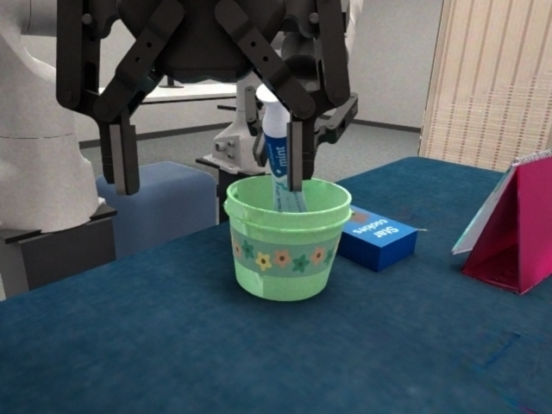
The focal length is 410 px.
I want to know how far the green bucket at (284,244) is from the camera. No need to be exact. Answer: Approximately 43 cm.
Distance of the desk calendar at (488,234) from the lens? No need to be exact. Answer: 54 cm or so.
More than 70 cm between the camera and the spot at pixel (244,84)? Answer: yes
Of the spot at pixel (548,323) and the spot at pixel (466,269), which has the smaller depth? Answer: The spot at pixel (548,323) is in front.
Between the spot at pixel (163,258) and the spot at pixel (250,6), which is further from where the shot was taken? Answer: That would be the spot at pixel (163,258).
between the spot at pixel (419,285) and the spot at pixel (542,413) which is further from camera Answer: Farther: the spot at pixel (419,285)
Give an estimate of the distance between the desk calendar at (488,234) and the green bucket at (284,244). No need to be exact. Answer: It comes to 29 cm.
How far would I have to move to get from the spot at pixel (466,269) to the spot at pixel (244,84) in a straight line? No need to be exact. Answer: Looks like 61 cm.
